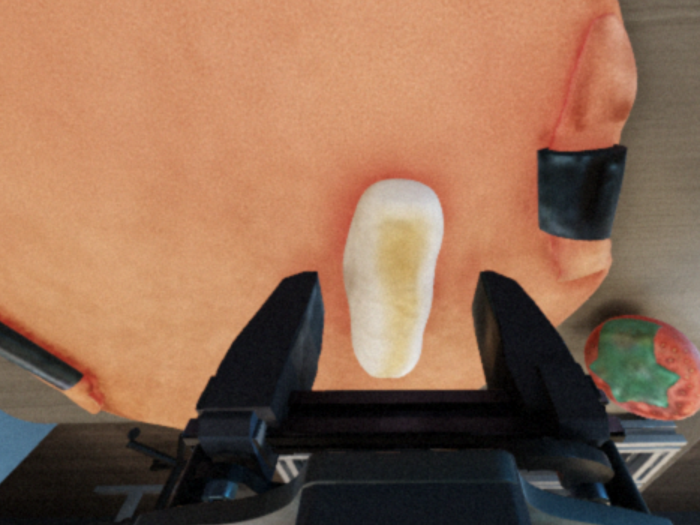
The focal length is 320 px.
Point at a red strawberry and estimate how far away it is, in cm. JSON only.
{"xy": [660, 378], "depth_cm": 12.2}
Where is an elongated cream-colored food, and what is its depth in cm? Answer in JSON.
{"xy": [396, 252], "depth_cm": 10.0}
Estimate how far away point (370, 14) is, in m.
0.082
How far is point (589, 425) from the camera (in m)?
0.066
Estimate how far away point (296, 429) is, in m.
0.072
